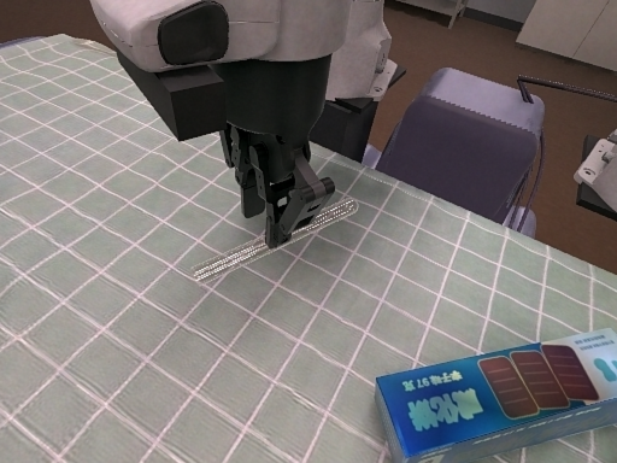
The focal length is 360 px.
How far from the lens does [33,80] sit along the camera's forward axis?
0.530 m

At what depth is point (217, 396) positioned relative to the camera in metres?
0.272

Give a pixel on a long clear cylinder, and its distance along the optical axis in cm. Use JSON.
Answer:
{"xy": [233, 262], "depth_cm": 33.4}

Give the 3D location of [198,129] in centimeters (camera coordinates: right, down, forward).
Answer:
(-5.3, -4.9, 17.2)

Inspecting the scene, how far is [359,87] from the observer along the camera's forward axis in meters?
0.582

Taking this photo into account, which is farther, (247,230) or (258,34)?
(247,230)

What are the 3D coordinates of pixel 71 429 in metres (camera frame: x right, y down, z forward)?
(-0.163, 0.137, 0.247)

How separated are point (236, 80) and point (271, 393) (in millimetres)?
223

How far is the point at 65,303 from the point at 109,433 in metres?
0.120

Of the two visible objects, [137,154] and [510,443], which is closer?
[510,443]

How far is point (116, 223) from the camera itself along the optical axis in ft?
1.217

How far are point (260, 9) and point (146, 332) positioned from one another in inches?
10.11

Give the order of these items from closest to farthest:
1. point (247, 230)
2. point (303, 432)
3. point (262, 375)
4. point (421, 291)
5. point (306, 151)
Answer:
point (306, 151) < point (303, 432) < point (262, 375) < point (421, 291) < point (247, 230)

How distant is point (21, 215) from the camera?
0.362m

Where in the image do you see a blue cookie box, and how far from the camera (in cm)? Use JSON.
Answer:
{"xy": [521, 411], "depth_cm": 24.2}

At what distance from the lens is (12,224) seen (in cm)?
35.3

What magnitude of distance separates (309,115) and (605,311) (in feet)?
1.213

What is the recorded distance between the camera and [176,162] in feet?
1.450

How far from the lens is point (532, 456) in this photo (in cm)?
27.1
